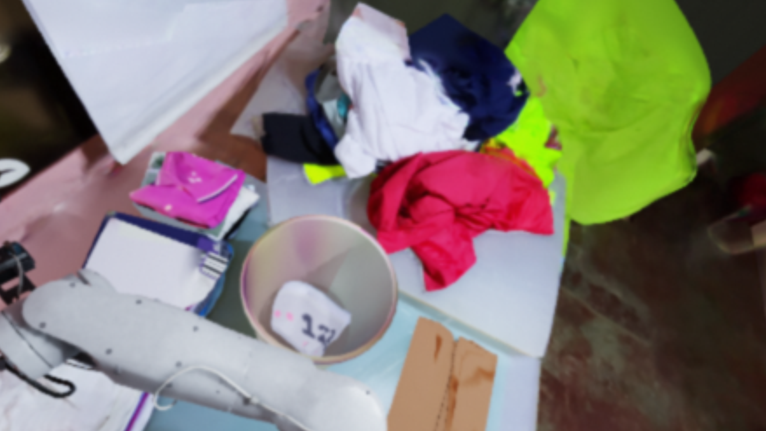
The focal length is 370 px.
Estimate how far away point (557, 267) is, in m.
1.154
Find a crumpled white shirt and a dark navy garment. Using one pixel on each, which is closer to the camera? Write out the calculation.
Crumpled white shirt: pixel (377, 84), depth ≈ 98.3 cm
Dark navy garment: pixel (496, 98), depth ≈ 110.5 cm
Depths: 98.3 < 110.5
Closer to the camera: crumpled white shirt
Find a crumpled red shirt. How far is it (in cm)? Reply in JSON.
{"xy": [442, 198], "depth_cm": 94.2}
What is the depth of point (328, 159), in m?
1.120
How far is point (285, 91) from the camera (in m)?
1.264
